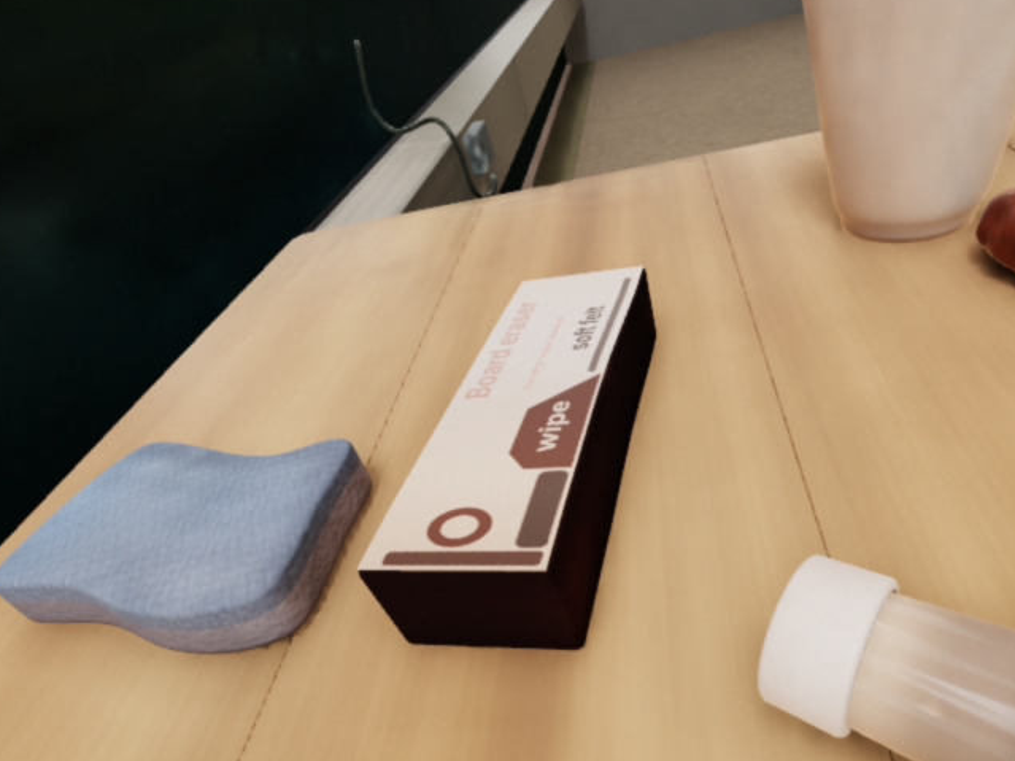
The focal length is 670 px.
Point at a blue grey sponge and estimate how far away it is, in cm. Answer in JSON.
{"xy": [269, 548], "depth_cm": 19.2}
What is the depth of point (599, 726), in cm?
15.3
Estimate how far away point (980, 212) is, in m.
0.305
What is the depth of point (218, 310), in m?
0.607
